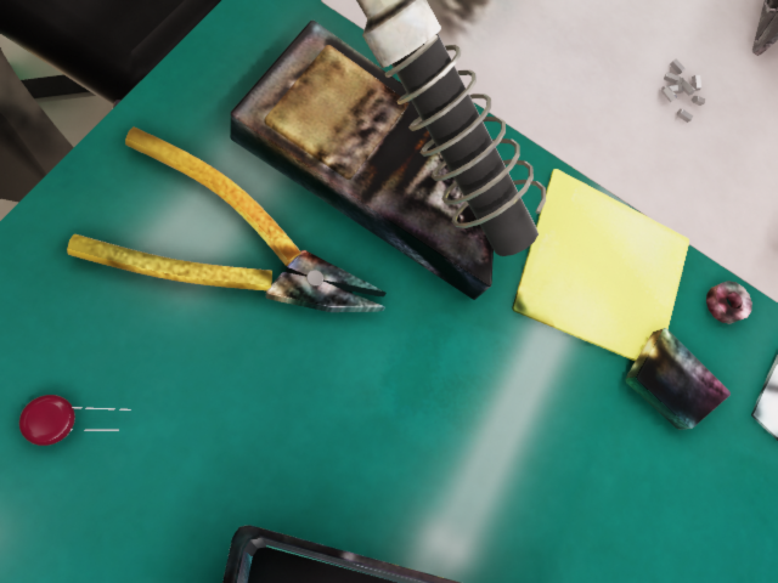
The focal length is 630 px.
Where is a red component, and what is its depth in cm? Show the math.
Pixel: (58, 414)
Edge pixels: (24, 409), (70, 432)
Span in pixels = sqrt((70 - 24)^2 + (432 - 409)^2) = 51 px
Actual span ≈ 1.9 cm
Distance from the camera = focal length * actual span / span in pixels = 630 * 1.9 / 51 = 23.5 cm
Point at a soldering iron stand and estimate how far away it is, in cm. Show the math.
Pixel: (402, 193)
Edge pixels: (282, 52), (531, 216)
Span in pixels = sqrt((531 - 282)^2 + (216 - 52)^2) = 298 px
Actual span ≈ 14.7 cm
Distance from the camera = focal length * actual span / span in pixels = 630 * 14.7 / 298 = 31.1 cm
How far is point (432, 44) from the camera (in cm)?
23.5
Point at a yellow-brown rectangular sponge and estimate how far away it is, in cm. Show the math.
Pixel: (323, 98)
Edge pixels: (296, 81), (377, 144)
Span in pixels = sqrt((377 - 296)^2 + (144 - 81)^2) = 103 px
Actual span ≈ 5.0 cm
Distance from the camera = focal length * actual span / span in pixels = 630 * 5.0 / 103 = 30.6 cm
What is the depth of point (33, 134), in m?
0.532
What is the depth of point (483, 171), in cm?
26.1
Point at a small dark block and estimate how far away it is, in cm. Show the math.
Pixel: (687, 377)
Edge pixels: (641, 350), (706, 415)
Span in pixels = sqrt((706 - 641)^2 + (415 - 350)^2) = 92 px
Actual span ≈ 4.4 cm
Distance from the camera = focal length * actual span / span in pixels = 630 * 4.4 / 92 = 30.1 cm
